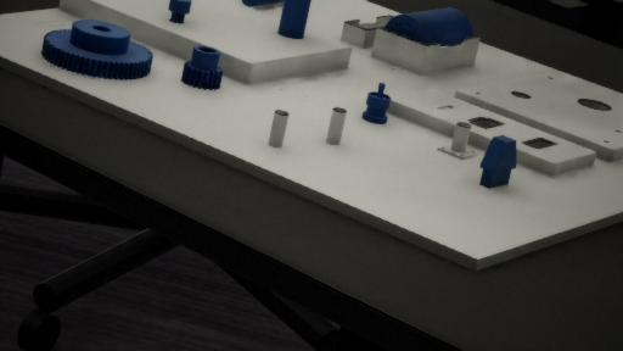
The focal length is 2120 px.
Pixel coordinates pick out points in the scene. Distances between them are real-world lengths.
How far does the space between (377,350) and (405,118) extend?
0.609 meters

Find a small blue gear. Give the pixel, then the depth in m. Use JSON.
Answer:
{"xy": [196, 76], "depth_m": 1.199}

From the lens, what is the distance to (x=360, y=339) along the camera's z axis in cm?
181.4

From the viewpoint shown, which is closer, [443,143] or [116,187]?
[116,187]

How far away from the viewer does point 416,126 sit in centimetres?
121.8

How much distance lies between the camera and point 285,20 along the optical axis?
129.6 centimetres

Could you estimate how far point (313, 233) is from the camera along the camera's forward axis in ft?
3.364

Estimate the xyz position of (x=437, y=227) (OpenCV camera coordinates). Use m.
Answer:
(0.063, 0.026, 1.052)

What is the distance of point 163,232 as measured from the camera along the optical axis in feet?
3.447

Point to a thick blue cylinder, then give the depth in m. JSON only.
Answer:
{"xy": [441, 20], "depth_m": 1.348}

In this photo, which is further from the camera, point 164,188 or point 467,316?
point 164,188

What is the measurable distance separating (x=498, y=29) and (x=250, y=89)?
0.350 metres

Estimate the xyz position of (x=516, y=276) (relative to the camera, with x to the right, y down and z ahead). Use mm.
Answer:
(99, 49, 1026)

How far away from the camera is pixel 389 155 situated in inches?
45.38

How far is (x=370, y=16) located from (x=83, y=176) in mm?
419

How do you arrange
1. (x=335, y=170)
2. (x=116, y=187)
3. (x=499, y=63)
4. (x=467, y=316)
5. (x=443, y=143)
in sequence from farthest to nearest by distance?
(x=499, y=63) > (x=443, y=143) > (x=335, y=170) > (x=116, y=187) > (x=467, y=316)

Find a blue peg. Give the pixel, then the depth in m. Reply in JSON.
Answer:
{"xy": [293, 27], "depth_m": 1.295}

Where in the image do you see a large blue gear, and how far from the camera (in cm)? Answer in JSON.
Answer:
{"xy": [123, 56], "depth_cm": 119.6}

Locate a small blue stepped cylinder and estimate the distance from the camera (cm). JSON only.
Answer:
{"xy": [377, 107], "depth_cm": 120.3}

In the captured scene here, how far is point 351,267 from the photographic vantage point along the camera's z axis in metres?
0.990

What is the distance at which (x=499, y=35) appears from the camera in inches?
59.24

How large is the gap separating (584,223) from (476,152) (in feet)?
0.328
